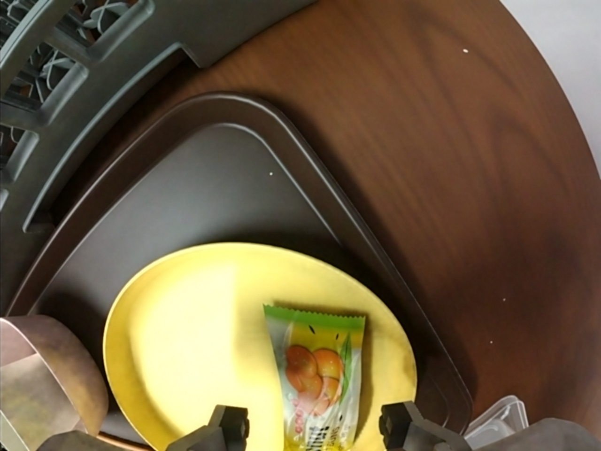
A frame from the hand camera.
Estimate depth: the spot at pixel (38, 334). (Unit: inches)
It's roughly 4.2 inches from the lens.

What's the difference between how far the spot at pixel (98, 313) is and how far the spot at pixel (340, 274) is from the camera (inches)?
1.0 inches more distance.

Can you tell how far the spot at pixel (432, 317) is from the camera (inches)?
5.8 inches from the camera.

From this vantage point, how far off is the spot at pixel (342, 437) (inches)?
Roughly 4.9 inches.

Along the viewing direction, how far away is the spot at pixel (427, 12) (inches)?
Depth: 5.4 inches.

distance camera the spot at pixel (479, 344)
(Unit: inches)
Around 5.9 inches.

